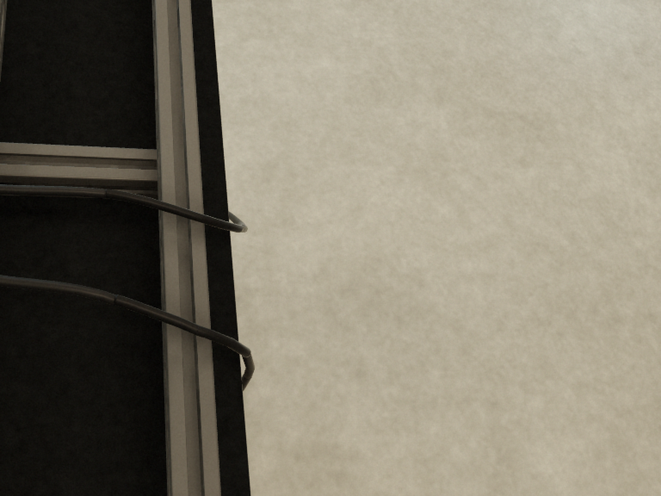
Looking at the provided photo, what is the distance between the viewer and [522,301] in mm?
1208

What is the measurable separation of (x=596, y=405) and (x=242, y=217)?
0.621 metres

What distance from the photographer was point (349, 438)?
1023 mm

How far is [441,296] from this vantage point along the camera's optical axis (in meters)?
1.170

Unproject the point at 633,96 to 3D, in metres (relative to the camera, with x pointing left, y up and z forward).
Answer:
(-0.619, 0.311, 1.519)

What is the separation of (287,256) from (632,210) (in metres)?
0.670

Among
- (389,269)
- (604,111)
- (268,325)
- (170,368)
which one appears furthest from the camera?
(604,111)

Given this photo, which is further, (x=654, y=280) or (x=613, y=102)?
(x=613, y=102)

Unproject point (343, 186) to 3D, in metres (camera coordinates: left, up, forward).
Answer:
(-0.022, 0.101, 1.217)

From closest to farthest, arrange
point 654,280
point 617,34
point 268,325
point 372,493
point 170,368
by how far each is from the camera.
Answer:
point 170,368
point 372,493
point 268,325
point 654,280
point 617,34

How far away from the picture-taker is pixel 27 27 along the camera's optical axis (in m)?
0.414

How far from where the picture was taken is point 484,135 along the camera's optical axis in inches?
53.35

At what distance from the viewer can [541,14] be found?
1561 millimetres

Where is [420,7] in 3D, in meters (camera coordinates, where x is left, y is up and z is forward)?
(-0.178, 0.476, 1.469)

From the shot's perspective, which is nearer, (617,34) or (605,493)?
(605,493)

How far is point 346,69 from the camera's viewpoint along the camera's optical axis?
4.392ft

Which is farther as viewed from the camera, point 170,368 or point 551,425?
point 551,425

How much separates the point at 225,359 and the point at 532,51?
51.59 inches

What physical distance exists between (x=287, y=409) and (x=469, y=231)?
0.445m

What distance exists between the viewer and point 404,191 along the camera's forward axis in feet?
4.090

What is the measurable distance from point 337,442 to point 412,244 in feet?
1.147

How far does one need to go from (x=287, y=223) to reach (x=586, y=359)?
526 millimetres

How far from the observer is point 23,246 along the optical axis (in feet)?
1.164
